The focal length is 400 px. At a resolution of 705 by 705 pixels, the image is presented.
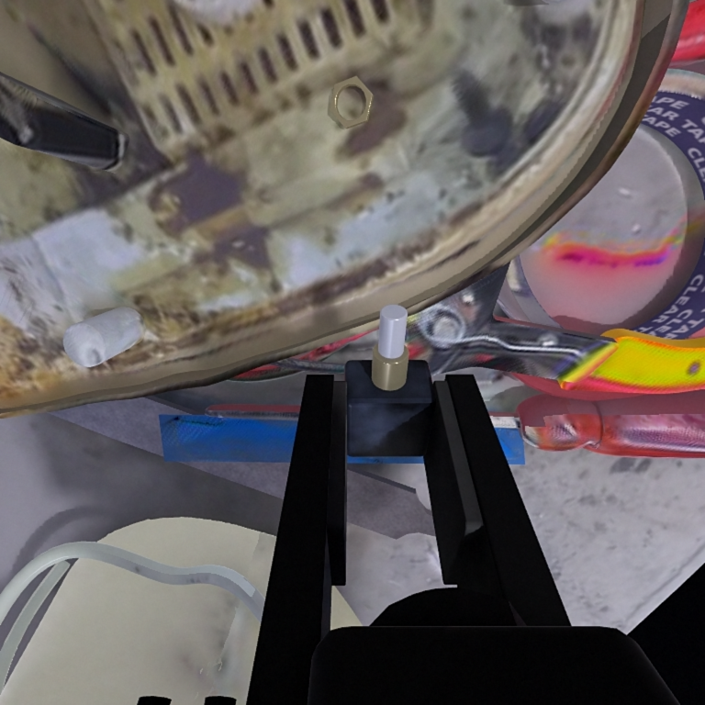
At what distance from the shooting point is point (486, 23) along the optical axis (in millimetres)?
97

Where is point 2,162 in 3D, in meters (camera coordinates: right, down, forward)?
(-0.123, -0.067, 0.140)

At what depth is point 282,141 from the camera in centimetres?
11.7

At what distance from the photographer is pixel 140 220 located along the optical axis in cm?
13.4

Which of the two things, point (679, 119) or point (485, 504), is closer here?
point (485, 504)

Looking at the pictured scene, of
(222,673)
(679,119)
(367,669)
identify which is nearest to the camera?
(367,669)

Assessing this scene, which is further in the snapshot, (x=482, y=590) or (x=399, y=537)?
(x=399, y=537)

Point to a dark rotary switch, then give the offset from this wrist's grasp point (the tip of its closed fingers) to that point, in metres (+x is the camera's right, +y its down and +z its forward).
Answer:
(374,402), offset (-0.004, -0.005, -0.012)

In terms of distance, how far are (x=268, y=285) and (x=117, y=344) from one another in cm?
5.6

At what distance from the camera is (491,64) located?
0.100 metres

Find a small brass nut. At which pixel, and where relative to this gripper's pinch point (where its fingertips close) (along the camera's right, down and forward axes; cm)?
(352, 81), offset (-0.9, -8.8, 0.1)

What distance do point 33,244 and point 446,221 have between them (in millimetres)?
151

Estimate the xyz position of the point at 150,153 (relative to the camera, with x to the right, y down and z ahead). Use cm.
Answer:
(-6.4, -6.3, 12.6)

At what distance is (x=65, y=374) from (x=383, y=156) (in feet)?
0.547

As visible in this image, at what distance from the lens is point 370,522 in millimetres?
204

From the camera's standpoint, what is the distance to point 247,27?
108mm

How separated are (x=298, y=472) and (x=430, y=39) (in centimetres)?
10.9

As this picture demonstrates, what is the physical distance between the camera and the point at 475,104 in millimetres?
104

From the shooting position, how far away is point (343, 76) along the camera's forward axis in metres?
0.108
